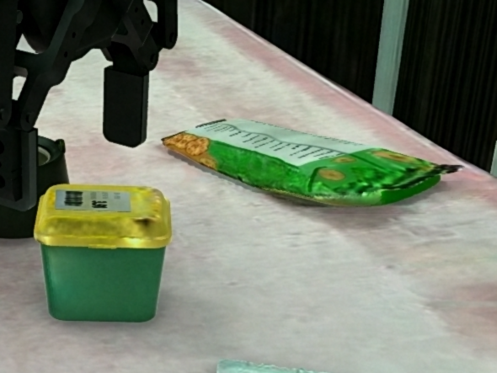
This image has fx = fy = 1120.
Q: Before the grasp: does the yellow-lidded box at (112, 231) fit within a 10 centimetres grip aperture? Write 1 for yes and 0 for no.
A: 1
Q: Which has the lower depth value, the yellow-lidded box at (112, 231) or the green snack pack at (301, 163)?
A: the yellow-lidded box
